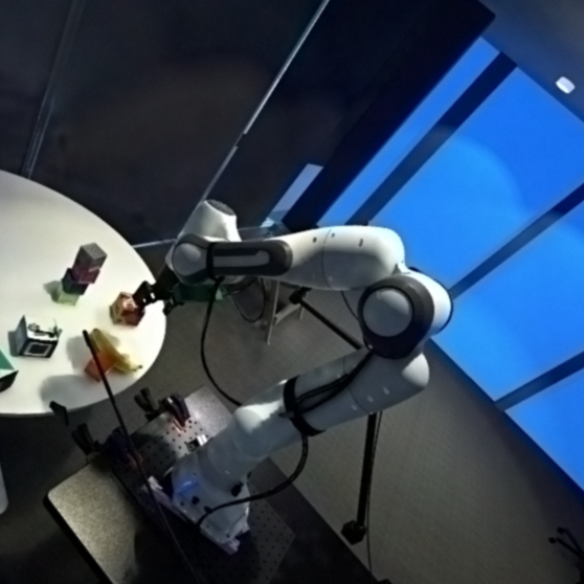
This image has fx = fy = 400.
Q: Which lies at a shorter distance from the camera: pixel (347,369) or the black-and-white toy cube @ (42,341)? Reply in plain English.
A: The closer one is pixel (347,369).
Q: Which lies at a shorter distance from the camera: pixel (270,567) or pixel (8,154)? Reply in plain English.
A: The closer one is pixel (270,567).
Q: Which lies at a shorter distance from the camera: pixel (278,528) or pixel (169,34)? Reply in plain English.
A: The closer one is pixel (278,528).
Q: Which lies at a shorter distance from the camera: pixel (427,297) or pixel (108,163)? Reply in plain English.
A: The closer one is pixel (427,297).
